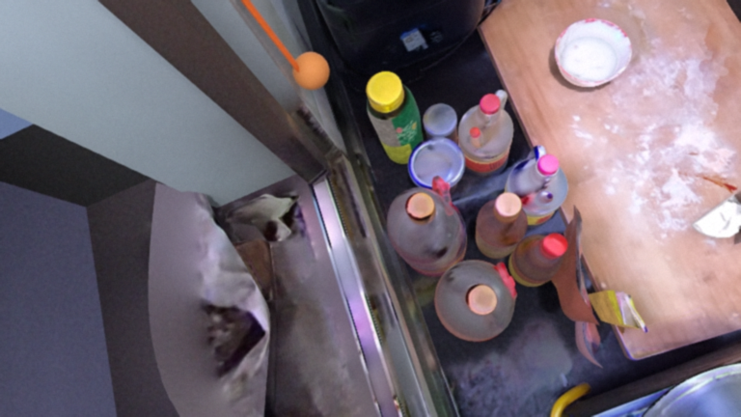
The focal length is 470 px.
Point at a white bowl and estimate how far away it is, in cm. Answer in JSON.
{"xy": [588, 55], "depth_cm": 79.6}
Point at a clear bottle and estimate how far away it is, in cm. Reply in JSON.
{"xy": [496, 129], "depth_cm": 68.3}
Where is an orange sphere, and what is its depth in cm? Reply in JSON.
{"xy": [316, 68], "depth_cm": 56.8}
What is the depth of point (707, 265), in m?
0.71
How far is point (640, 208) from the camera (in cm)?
75.2
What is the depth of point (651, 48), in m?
0.81
